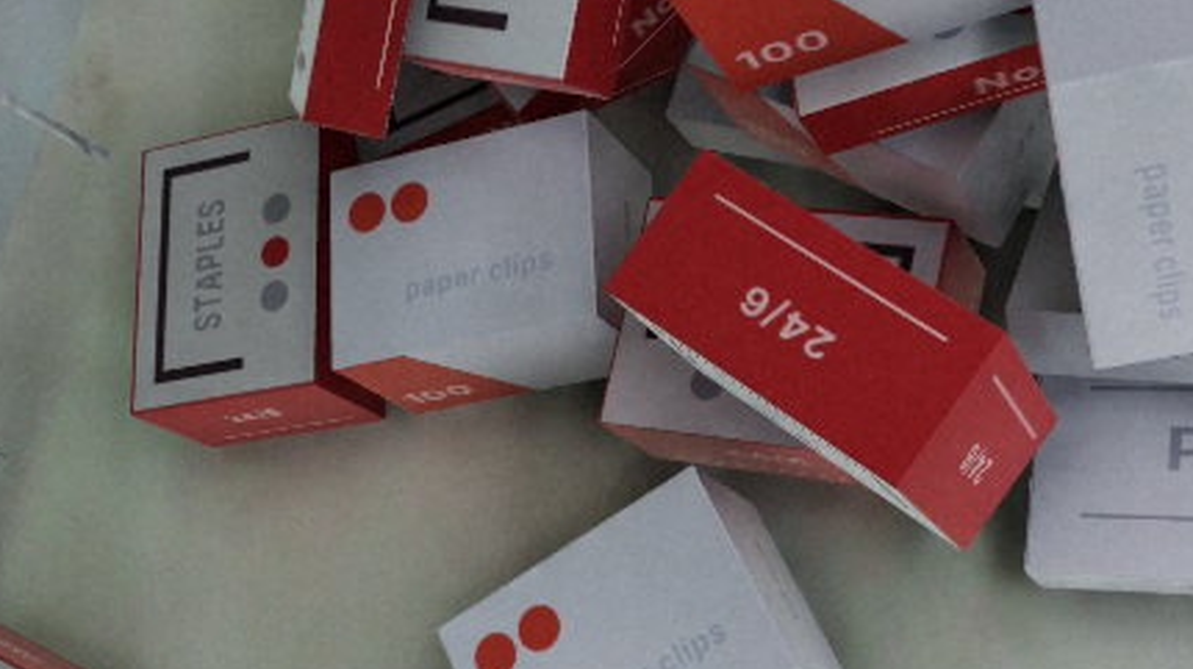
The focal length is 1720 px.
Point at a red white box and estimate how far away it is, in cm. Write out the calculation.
Location: (878, 326)
Edges: (655, 216), (1023, 469)
Apparent span = sqrt((1023 - 655)^2 + (469 - 216)^2) = 447 px
True span ≈ 6.4 cm
Distance from the camera = focal length * true span / apparent span = 1720 * 6.4 / 447 = 24.6 cm
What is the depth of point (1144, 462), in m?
0.259
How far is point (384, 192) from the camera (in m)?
0.300
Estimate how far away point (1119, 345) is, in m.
0.239
